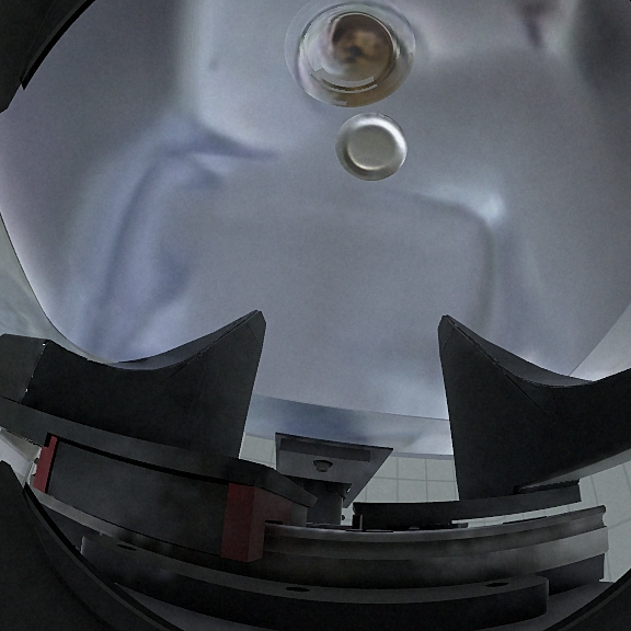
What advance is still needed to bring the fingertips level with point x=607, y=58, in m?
Point x=607, y=58: 0.140 m.
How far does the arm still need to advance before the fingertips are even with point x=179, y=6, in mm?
About 230 mm along the axis.
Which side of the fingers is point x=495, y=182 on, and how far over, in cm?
13.0 cm to the right or so.
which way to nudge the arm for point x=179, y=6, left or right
For point x=179, y=6, it's left.
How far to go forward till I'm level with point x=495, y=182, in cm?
About 18.9 cm.
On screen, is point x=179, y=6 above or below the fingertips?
Point x=179, y=6 appears above the fingertips in the picture.
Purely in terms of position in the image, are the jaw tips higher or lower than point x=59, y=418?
In the image, the jaw tips appear higher than point x=59, y=418.
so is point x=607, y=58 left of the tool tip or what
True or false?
false
